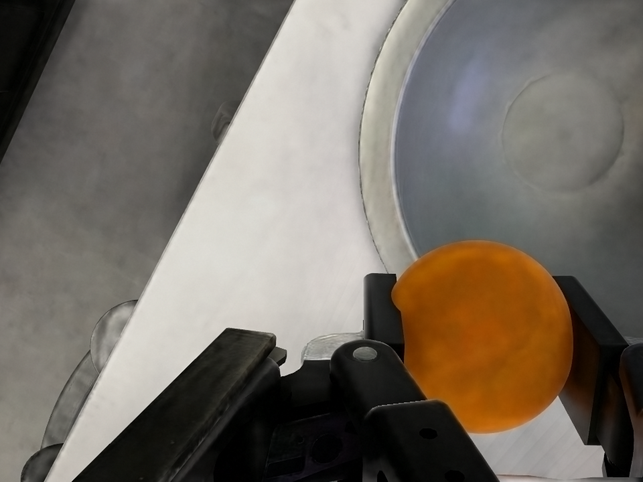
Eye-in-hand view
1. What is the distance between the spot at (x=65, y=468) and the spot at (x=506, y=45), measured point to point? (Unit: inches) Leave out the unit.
8.8
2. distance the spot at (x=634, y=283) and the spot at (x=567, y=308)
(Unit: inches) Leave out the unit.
5.6
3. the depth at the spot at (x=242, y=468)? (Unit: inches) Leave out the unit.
4.8
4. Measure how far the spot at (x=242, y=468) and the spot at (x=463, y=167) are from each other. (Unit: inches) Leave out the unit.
7.4
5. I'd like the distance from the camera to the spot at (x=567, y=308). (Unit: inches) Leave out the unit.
5.9
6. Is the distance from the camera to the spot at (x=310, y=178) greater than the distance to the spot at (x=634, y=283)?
No.
